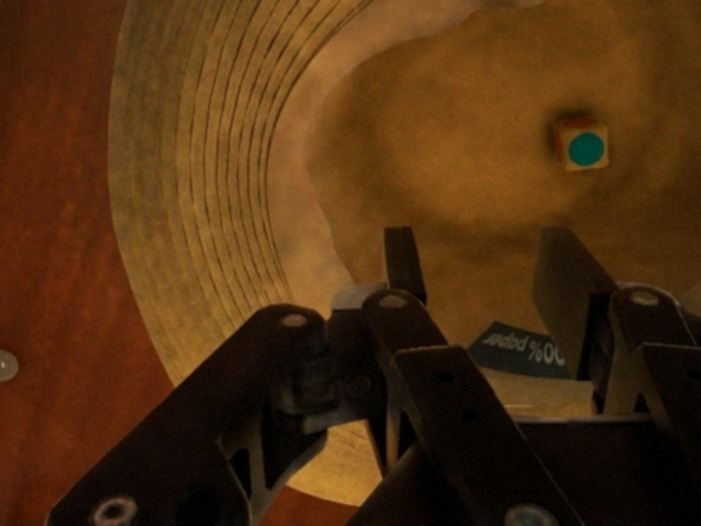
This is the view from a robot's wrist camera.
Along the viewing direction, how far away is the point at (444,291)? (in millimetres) 325 mm
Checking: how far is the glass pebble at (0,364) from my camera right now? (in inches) 14.9 in
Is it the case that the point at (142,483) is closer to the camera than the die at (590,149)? yes
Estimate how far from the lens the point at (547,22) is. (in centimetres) 30.4 cm
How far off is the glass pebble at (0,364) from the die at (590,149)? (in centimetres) 33.5 cm
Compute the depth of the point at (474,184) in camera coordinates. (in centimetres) 33.8 cm
